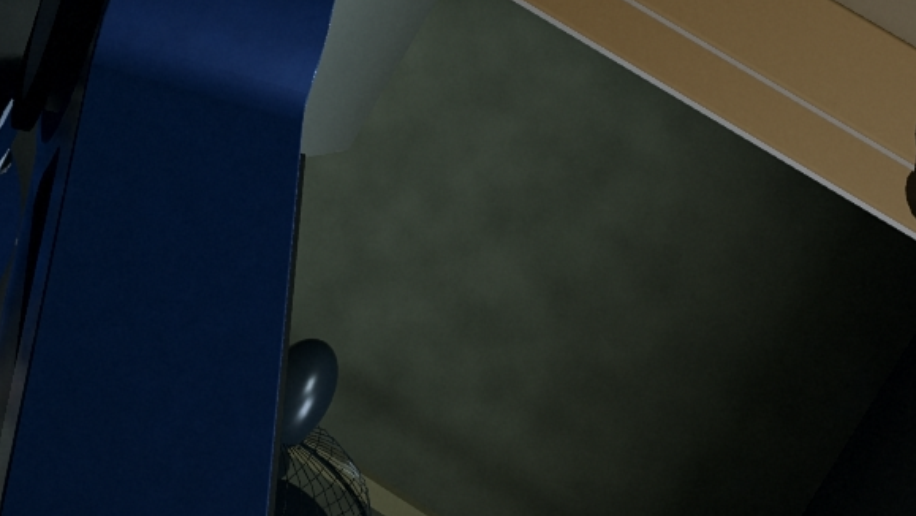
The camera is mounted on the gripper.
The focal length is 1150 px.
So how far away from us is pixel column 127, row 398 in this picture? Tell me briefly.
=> Around 20.1 cm.
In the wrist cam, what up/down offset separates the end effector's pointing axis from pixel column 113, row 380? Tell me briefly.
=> Should be 8.7 cm down.
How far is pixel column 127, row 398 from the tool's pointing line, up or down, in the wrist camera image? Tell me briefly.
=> Around 9.0 cm down, I think.
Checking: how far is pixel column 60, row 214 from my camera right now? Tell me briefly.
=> Around 20.9 cm.
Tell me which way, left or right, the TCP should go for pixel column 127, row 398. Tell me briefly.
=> Confirmed: left.
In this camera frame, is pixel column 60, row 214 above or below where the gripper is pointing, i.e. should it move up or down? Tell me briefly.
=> Down, in the image.
